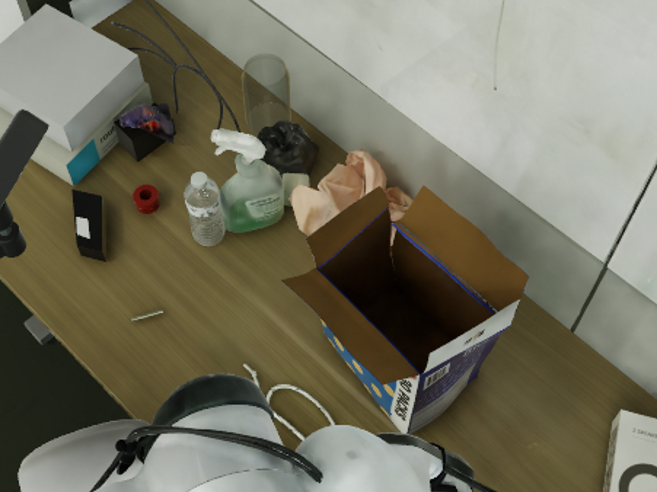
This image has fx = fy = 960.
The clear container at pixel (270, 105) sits 183 centimetres from the camera.
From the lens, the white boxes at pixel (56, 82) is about 179 centimetres away.
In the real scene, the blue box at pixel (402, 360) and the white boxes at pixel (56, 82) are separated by 87 centimetres, point to point.
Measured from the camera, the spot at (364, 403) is 164 centimetres away.
